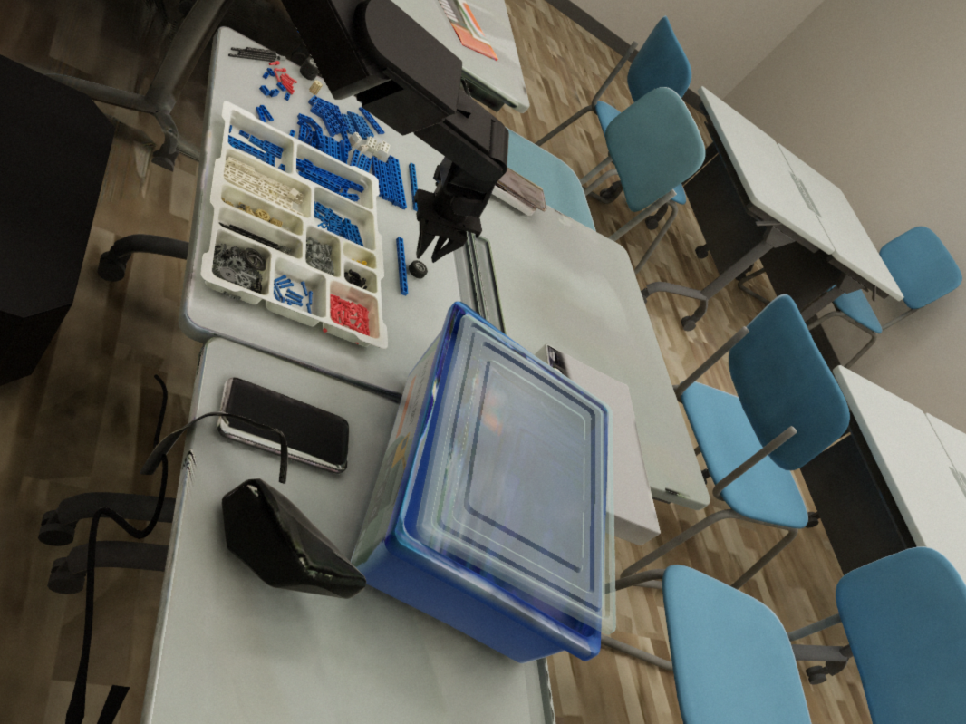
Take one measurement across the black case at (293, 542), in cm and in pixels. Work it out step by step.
Physical size ~ 7.6 cm
Edges: (259, 577), (313, 523)
Size in the image = sqrt((313 - 259)**2 + (577 - 523)**2) = 76 px
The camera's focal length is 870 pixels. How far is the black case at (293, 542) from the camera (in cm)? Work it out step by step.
Depth = focal length * physical size / size in the image = 870 * 7.6 / 76 = 87.0 cm
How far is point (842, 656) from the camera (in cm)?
248.9
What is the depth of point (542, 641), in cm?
100.6
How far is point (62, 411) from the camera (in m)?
1.581
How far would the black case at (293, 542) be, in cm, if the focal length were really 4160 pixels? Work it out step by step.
Depth = focal length * physical size / size in the image = 4160 * 7.6 / 76 = 416.0 cm
